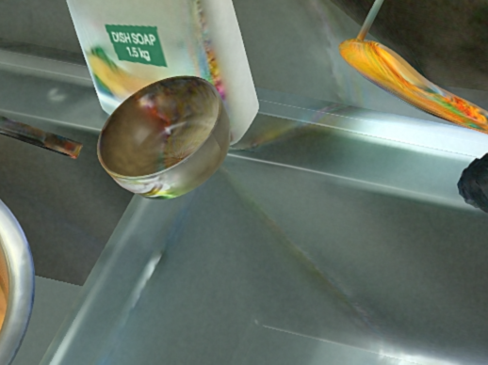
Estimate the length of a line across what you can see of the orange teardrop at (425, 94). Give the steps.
Physical size: about 13.6 cm
Endpoints: (342, 41), (487, 134)
Size in pixels = sqrt((487 - 342)^2 + (134 - 41)^2) = 172 px
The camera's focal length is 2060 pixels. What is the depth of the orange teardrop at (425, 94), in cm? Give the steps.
Distance from the camera = focal length * physical size / size in pixels = 2060 * 13.6 / 172 = 162.9 cm
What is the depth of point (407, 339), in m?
1.961
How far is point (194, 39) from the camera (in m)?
1.789
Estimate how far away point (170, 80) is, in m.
1.665
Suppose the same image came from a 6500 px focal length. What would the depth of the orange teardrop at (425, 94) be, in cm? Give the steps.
Distance from the camera = focal length * physical size / size in pixels = 6500 * 13.6 / 172 = 514.0 cm
